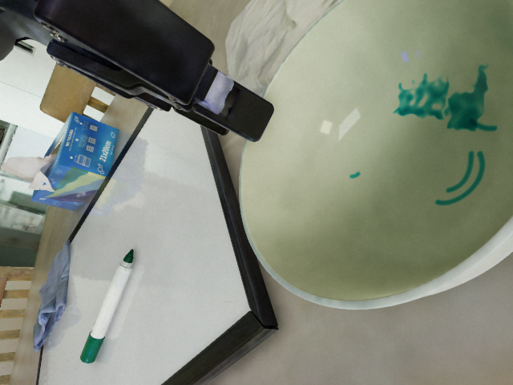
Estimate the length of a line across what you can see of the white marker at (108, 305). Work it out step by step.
Real span: about 12.1 cm
Opposite edges: (95, 338), (132, 248)
Span in the image = sqrt((132 - 95)^2 + (338 - 248)^2) = 97 px
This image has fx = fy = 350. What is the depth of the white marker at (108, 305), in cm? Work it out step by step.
Depth = focal length * real span / span in the image = 350 * 12.1 / 97 = 43.7 cm
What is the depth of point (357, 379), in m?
0.196
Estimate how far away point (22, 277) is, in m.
1.099
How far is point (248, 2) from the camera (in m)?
0.439
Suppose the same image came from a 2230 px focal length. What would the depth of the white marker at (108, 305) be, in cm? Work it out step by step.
Depth = focal length * real span / span in the image = 2230 * 12.1 / 97 = 278.2 cm
